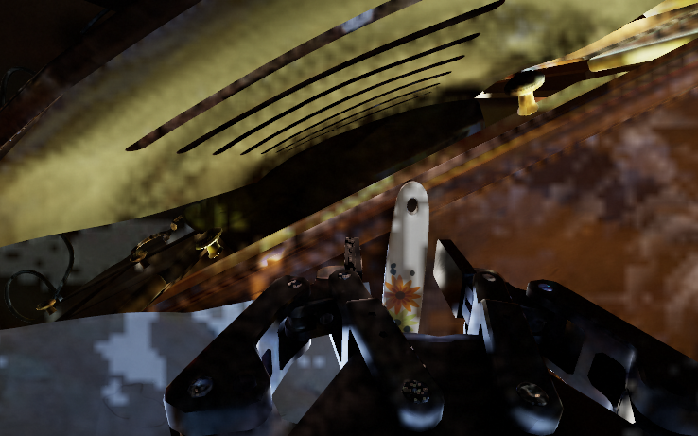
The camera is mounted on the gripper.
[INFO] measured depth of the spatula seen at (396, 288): 17.7 cm.
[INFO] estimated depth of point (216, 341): 8.8 cm.
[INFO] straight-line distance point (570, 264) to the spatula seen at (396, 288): 10.0 cm.
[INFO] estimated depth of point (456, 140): 46.1 cm.
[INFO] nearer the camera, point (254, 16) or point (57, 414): Point (254, 16).
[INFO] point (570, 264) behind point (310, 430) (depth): 11.5 cm.
